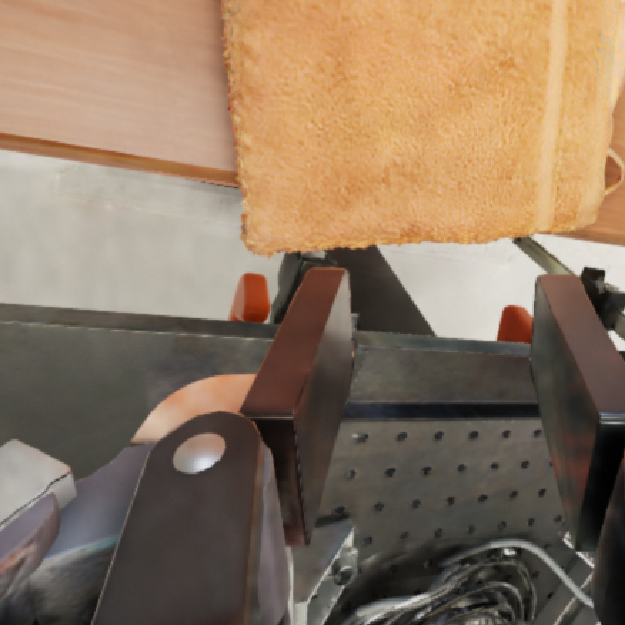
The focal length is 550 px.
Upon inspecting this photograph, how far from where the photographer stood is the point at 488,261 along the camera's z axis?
116.3 centimetres

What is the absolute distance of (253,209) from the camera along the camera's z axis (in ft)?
0.728

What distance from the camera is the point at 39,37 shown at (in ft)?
0.613

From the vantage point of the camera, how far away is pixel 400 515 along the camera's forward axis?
0.391 meters

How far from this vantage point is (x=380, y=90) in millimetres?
203

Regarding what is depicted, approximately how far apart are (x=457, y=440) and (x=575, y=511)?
0.307 metres

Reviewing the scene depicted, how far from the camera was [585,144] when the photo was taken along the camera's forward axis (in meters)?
0.230

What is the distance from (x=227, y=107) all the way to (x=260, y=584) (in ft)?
0.578

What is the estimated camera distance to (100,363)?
0.306 meters

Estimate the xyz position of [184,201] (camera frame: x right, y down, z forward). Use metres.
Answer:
(-0.202, -0.206, 0.981)

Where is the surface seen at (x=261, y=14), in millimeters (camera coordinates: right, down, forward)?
(-18, -107, 182)

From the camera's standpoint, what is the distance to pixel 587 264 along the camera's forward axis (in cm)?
122.2

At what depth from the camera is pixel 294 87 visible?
19.8 cm

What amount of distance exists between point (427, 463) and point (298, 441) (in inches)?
12.51

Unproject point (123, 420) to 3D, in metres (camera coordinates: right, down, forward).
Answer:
(-0.085, 0.043, 0.326)
